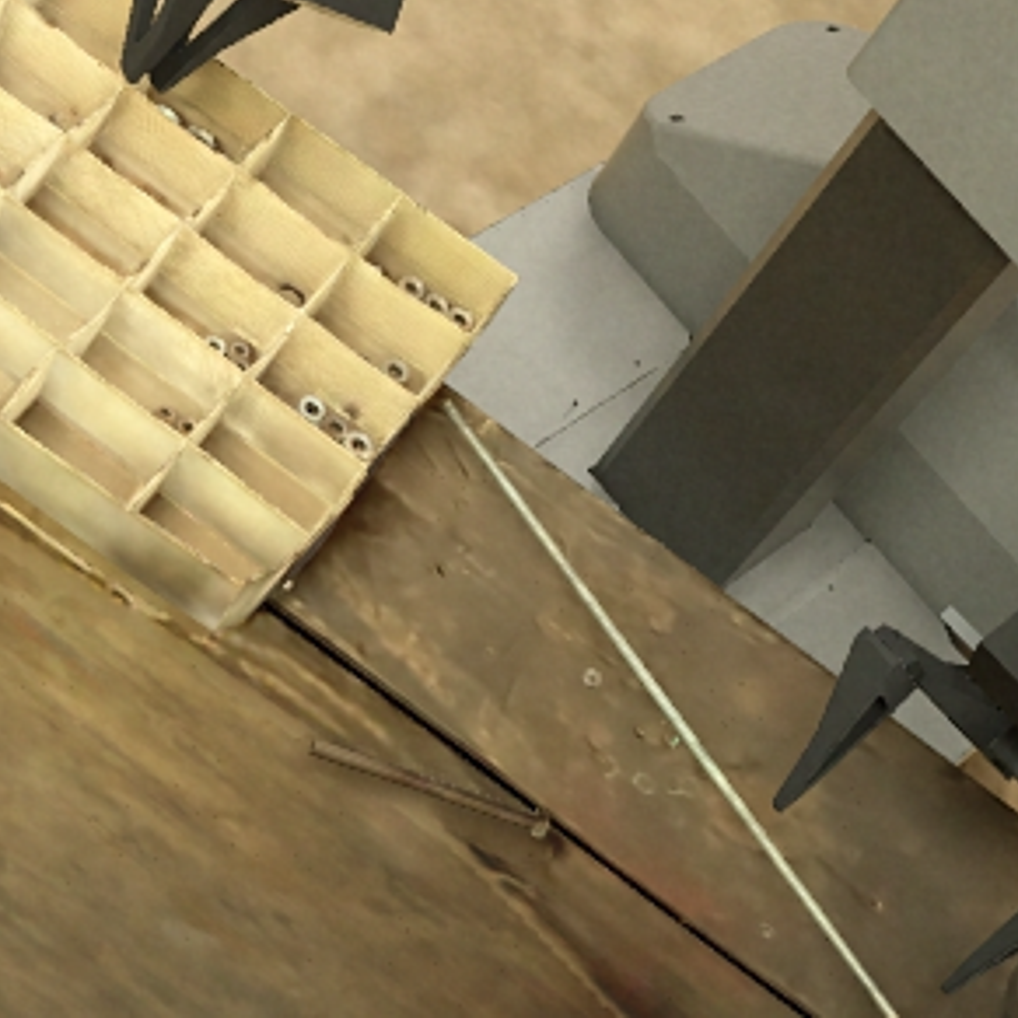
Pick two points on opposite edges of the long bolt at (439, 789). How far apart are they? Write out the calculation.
True size ≈ 10.1 cm
Endpoints: (311, 747), (548, 826)
Size in pixels = sqrt((548 - 311)^2 + (826 - 747)^2) = 250 px
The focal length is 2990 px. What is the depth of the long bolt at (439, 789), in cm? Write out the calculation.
Depth = focal length * true size / size in pixels = 2990 * 10.1 / 250 = 120.8 cm
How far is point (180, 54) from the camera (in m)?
1.234
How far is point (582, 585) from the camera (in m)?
1.284
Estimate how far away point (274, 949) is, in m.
1.141
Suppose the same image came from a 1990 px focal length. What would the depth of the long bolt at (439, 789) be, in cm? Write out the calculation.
Depth = focal length * true size / size in pixels = 1990 * 10.1 / 250 = 80.4 cm
